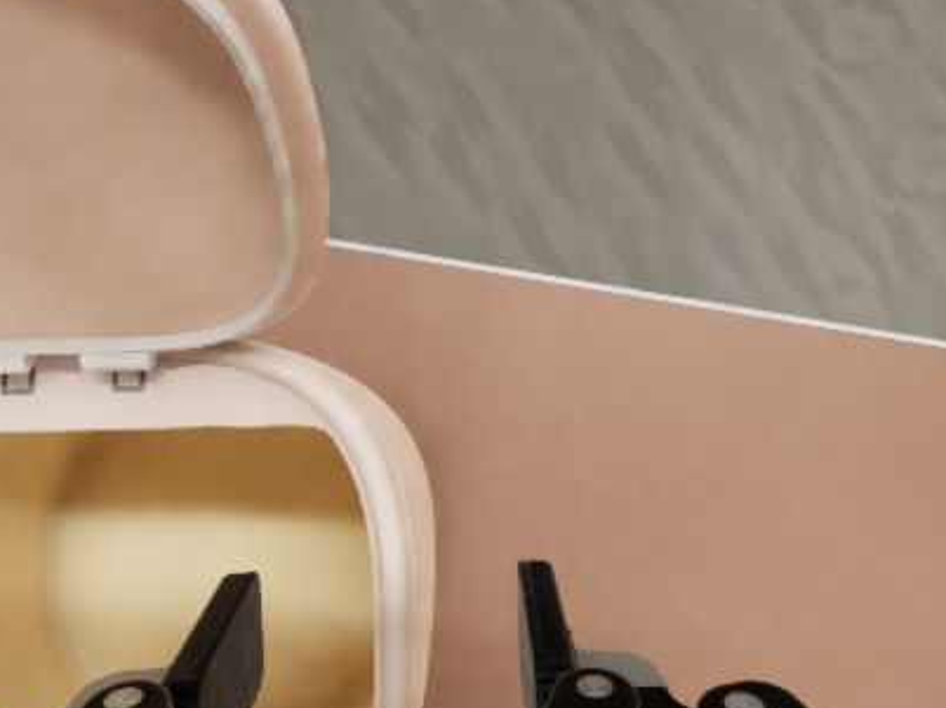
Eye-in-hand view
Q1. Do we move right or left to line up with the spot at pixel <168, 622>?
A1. Left

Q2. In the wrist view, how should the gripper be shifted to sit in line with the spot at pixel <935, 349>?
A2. 17.9 cm to the right and 2.3 cm up

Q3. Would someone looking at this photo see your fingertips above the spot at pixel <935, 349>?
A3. No

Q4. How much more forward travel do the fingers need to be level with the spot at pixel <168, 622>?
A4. ~10.5 cm

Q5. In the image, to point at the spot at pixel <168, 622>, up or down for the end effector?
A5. Down

